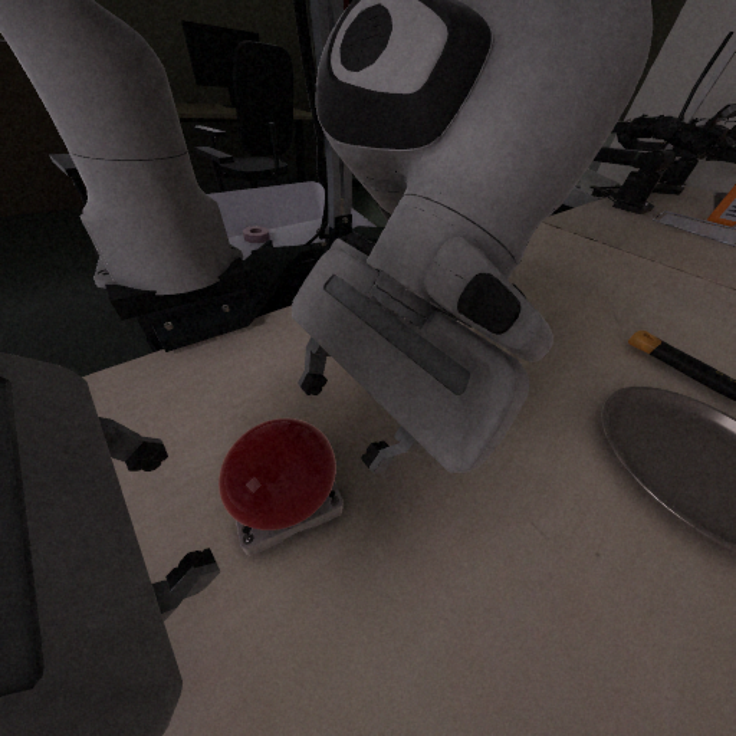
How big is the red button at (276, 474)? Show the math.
Real size ≈ 9.0 cm
Endpoints: (254, 425), (301, 530)
Apparent size = √((301 - 254)² + (530 - 425)²) = 115 px
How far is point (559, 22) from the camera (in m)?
0.14
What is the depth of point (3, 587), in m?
0.10
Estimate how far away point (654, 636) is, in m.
0.22
